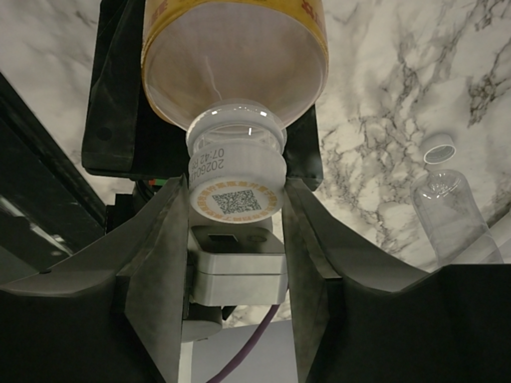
fingertips to the clear bottle at (444, 189) along approach axis	18.2 centimetres
the clear bottle at (444, 189) offset left or right of the jaws	20.9 centimetres right
